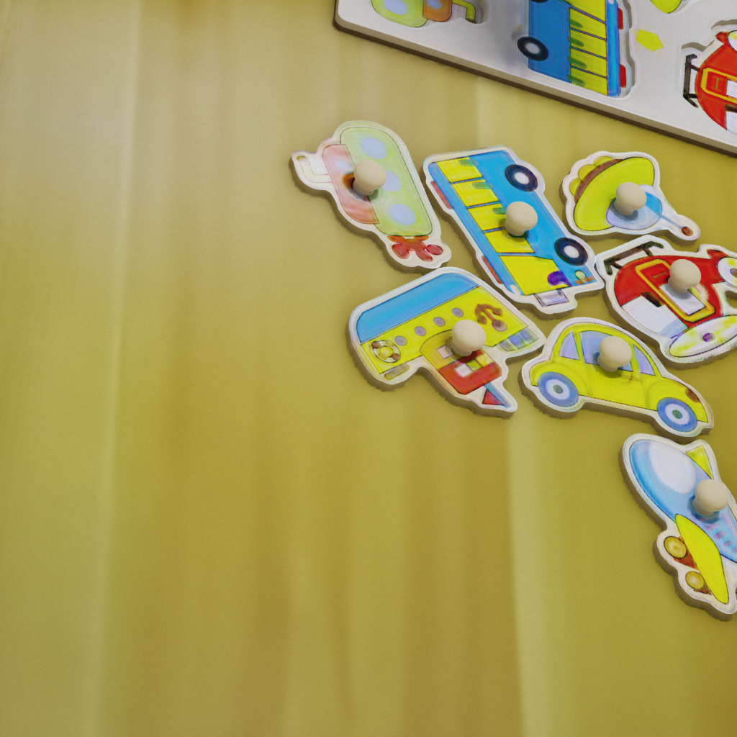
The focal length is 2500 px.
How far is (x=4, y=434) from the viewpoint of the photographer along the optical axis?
759mm

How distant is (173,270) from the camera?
0.832 m

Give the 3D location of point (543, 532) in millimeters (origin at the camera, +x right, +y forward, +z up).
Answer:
(57, 818, -54)

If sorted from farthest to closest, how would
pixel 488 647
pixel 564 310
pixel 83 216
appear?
1. pixel 564 310
2. pixel 83 216
3. pixel 488 647

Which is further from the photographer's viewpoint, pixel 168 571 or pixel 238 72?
pixel 238 72

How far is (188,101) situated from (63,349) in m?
0.137

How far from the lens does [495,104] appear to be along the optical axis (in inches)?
37.61

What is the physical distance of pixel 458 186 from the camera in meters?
0.910

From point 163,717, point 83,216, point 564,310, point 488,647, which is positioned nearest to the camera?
point 163,717

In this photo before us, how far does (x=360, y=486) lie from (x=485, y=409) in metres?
0.063

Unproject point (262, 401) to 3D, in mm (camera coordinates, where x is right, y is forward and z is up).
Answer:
(-34, 808, -11)

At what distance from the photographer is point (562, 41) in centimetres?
99.4

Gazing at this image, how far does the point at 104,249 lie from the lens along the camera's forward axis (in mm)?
826

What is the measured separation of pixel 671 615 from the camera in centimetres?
81.6

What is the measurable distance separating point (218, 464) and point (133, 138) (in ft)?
0.464

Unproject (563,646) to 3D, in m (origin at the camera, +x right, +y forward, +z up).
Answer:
(0.062, 0.789, -0.088)

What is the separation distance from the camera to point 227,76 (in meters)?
0.907

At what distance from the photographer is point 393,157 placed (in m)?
0.907

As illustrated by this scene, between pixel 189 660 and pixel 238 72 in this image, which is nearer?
pixel 189 660

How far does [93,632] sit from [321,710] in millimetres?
71

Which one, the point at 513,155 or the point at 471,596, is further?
the point at 513,155

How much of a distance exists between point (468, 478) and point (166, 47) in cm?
20.3

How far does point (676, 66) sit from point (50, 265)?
0.312m
